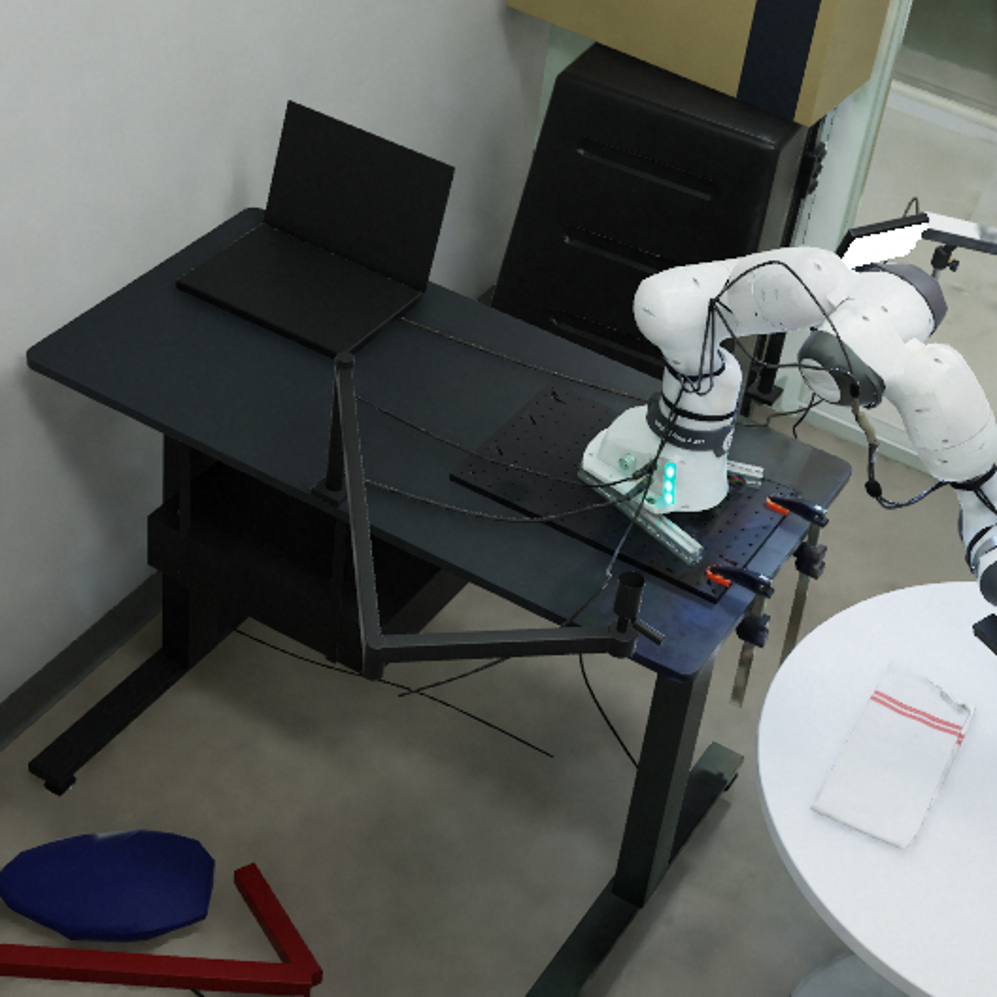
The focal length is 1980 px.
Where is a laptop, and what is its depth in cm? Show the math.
Position in the image: (346, 282)
Endpoints: (279, 334), (370, 132)
Span in pixels = √((370 − 279)² + (334 − 132)²) = 222 px
True span ≈ 38.8 cm
Depth = focal length × true span / span in pixels = 1980 × 38.8 / 222 = 346.1 cm
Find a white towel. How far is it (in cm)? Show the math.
Position in the image: (897, 733)
Endpoints: (849, 732), (943, 783)
Span in pixels = √((943 − 849)² + (783 − 732)²) = 107 px
True span ≈ 15.0 cm
Depth = focal length × true span / span in pixels = 1980 × 15.0 / 107 = 277.6 cm
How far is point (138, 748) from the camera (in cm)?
363.0
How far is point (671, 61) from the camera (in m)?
4.066
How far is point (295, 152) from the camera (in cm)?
341.5
